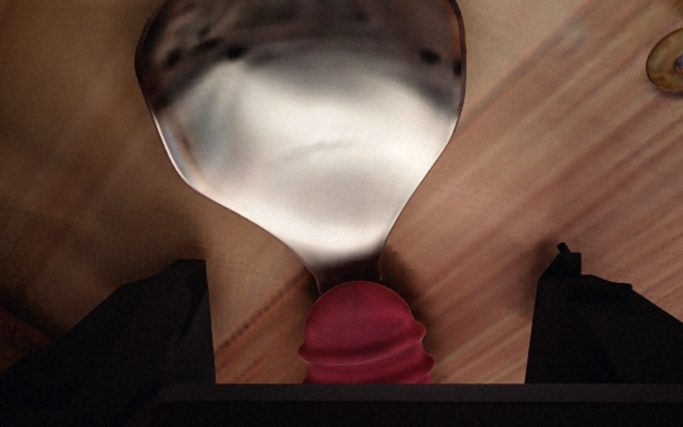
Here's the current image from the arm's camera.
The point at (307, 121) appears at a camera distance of 8 cm.
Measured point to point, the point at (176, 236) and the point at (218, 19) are 4 cm apart.
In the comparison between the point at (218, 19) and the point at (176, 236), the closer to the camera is the point at (218, 19).
